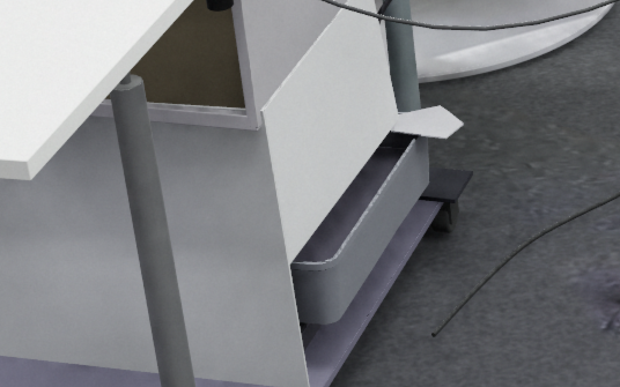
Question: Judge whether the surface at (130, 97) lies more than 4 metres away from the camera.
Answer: No.

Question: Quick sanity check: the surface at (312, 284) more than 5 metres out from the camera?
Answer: No.

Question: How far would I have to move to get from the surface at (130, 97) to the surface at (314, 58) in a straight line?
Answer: ~0.50 metres.

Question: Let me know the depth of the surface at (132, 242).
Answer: ~3.08 metres.

